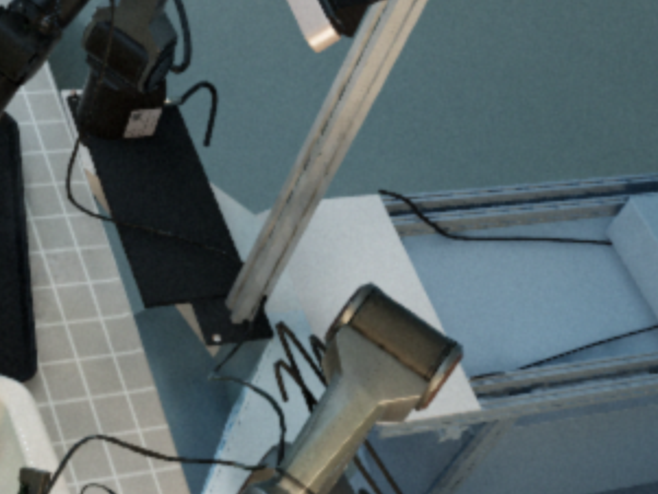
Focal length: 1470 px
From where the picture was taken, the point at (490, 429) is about 1.88 m away.
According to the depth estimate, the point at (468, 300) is 1.85 m from the camera.
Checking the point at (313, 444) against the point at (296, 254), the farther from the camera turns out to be the point at (296, 254).
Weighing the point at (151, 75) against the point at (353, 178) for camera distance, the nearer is the point at (151, 75).
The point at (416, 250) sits 1.87 m from the camera.
